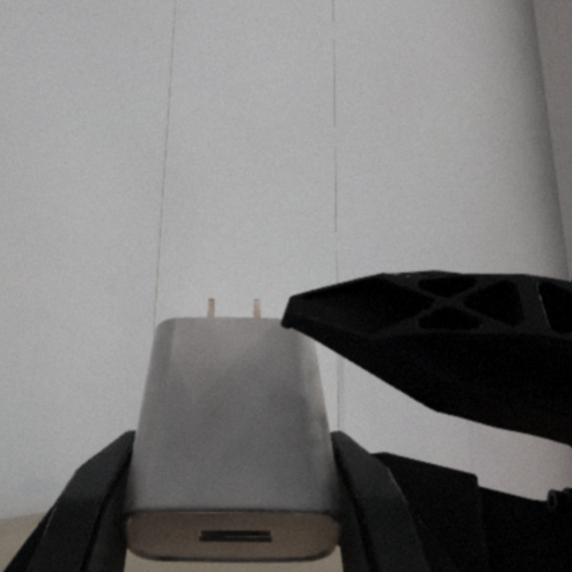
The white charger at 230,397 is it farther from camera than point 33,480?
No
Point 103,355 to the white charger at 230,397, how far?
0.714 meters
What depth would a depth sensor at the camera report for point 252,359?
0.108 meters
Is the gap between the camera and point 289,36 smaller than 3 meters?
Yes
